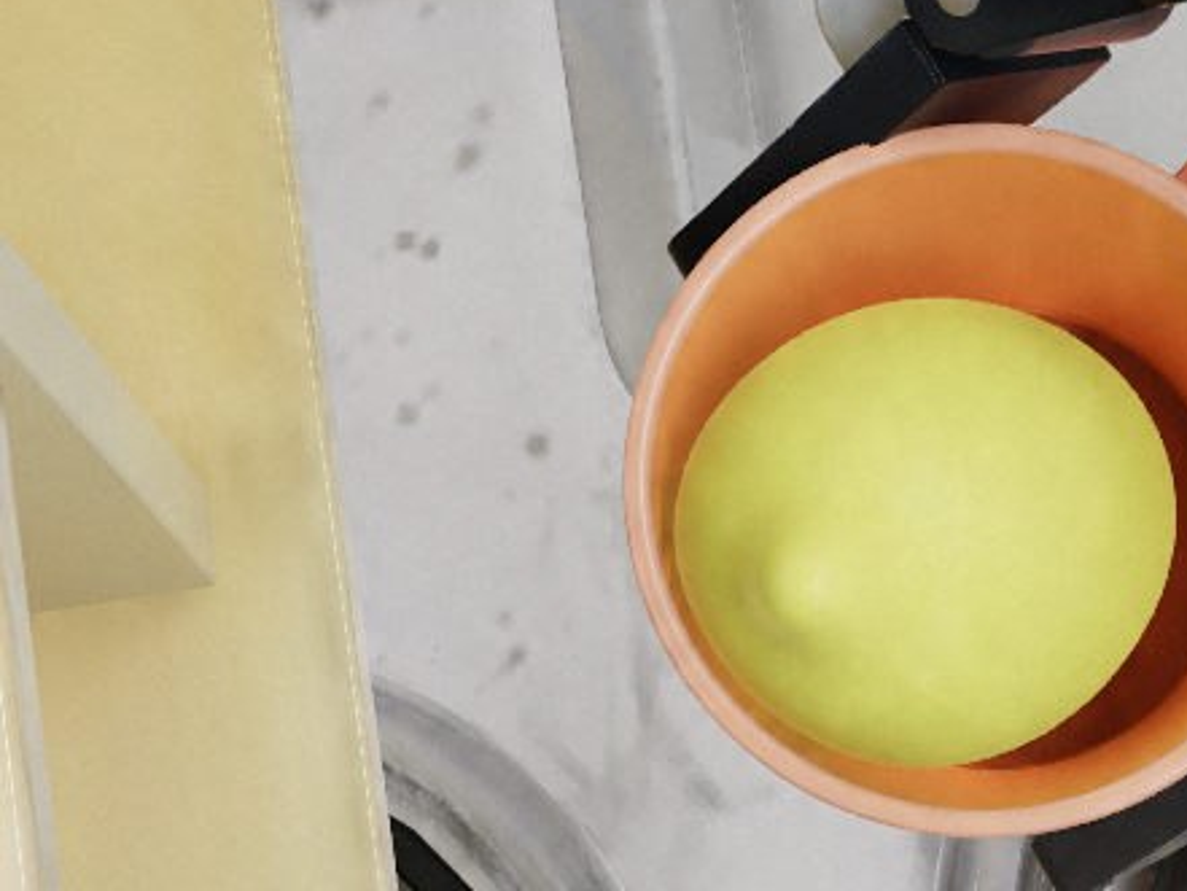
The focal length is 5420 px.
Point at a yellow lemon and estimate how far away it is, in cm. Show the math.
Pixel: (932, 488)
Edges: (755, 699), (1099, 355)
Size in pixels = sqrt((1099 - 755)**2 + (699 - 355)**2) = 486 px
Real size ~ 4.0 cm
Distance from the camera = focal length * real size / size in pixels = 5420 * 4.0 / 486 = 44.6 cm
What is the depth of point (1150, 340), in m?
0.469
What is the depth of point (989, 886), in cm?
69.2
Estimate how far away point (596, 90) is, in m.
0.727
